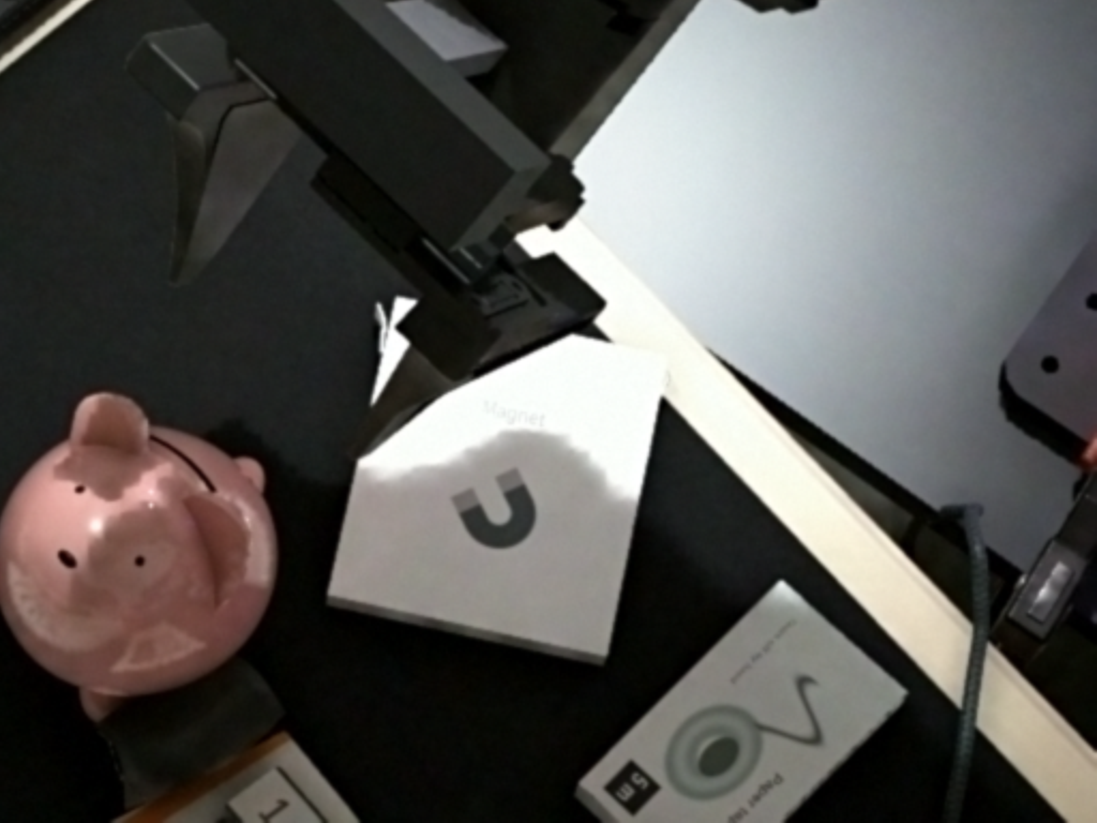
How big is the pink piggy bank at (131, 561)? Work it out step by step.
Physical size ≈ 8.0 cm
Endpoints: (47, 669), (220, 450)
Size in the image = √((220 − 47)² + (669 − 450)²) = 279 px
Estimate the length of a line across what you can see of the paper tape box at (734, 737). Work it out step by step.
Physical size ≈ 4.9 cm
Endpoints: (679, 682), (801, 804)
Size in the image = √((801 − 679)² + (804 − 682)²) = 173 px
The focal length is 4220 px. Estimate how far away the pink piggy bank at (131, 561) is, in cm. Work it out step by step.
Depth = focal length × physical size / size in the image = 4220 × 8.0 / 279 = 121.0 cm
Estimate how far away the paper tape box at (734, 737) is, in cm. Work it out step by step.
Depth = focal length × physical size / size in the image = 4220 × 4.9 / 173 = 119.5 cm
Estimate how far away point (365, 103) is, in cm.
96.3
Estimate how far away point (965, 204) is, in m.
1.320
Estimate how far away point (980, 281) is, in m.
1.311
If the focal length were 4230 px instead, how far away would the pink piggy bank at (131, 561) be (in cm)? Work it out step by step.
Depth = focal length × physical size / size in the image = 4230 × 8.0 / 279 = 121.3 cm
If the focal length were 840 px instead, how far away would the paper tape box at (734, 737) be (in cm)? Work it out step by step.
Depth = focal length × physical size / size in the image = 840 × 4.9 / 173 = 23.8 cm
